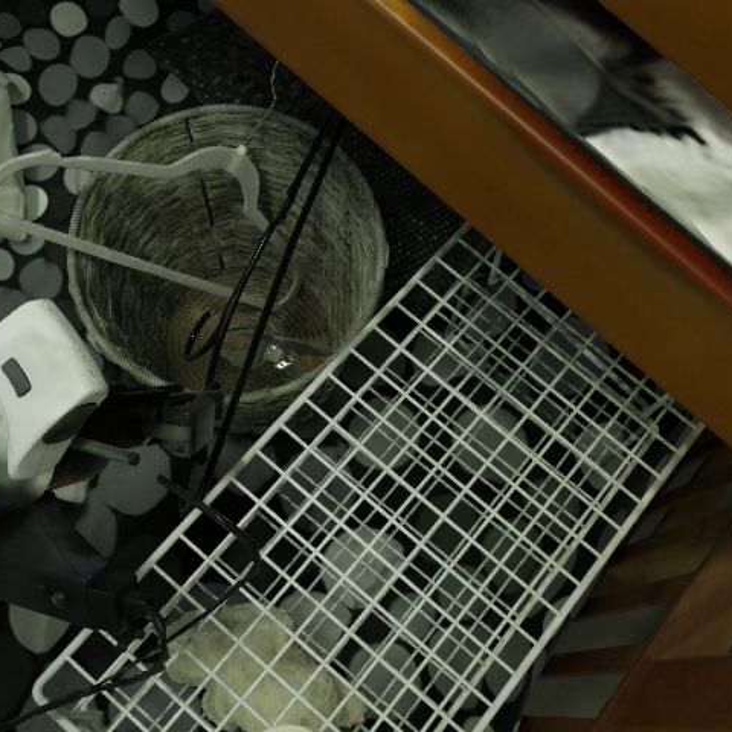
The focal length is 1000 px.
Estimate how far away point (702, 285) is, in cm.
41.9
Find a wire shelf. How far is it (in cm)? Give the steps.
Location: (606, 554)
Edge pixels: (252, 446), (521, 677)
Size in the image = √((521 - 252)² + (677 - 446)²) = 355 px
Real size ≈ 25.1 cm
Depth = focal length · real size / size in the image = 1000 · 25.1 / 355 = 70.7 cm
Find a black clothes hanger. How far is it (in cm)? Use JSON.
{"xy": [197, 473], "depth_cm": 74.7}
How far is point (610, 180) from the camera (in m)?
0.421
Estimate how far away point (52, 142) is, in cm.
116.2
